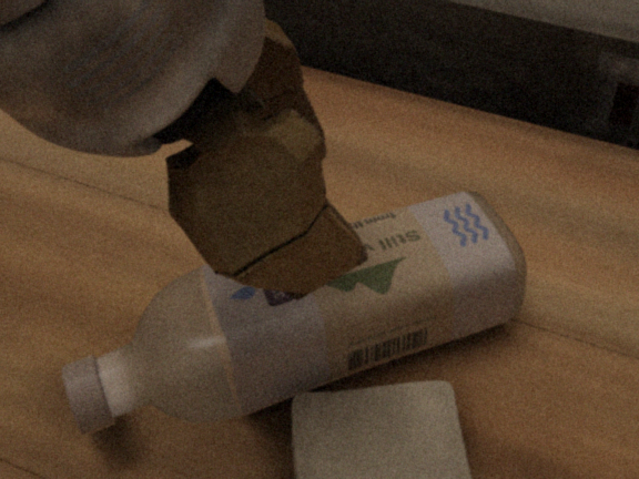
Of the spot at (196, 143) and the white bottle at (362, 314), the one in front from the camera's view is the spot at (196, 143).
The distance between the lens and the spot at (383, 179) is 19.6 in.
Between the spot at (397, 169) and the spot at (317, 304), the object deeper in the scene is the spot at (397, 169).
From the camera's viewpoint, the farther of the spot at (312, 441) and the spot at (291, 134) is the spot at (312, 441).
